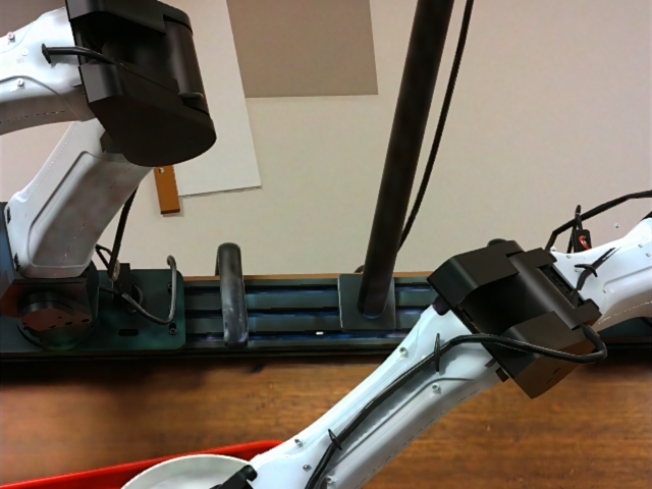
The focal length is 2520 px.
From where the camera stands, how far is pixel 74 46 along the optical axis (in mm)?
1608

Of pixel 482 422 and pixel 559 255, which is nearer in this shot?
pixel 559 255

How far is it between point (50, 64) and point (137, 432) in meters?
0.47

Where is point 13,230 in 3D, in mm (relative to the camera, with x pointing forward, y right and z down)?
(1856, -230, -10)

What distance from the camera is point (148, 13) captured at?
5.461 ft

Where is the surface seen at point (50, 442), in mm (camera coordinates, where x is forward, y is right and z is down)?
(1988, -218, 156)

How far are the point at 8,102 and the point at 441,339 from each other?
0.32 metres

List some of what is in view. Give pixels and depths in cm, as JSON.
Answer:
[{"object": "thin black cable", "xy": [459, 52], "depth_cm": 171.6}]

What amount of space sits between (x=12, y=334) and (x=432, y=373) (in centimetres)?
46.2

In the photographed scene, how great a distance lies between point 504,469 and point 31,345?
39.0cm

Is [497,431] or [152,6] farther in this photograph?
[497,431]

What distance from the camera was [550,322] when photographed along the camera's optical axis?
1.68m

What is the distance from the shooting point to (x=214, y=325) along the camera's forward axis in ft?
6.64

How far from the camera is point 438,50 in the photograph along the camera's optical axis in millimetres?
1661

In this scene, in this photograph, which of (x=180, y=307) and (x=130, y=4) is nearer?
(x=130, y=4)

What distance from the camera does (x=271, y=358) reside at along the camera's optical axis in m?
2.04

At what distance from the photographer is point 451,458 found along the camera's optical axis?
2.01m

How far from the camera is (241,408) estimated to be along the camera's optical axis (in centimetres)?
201.6
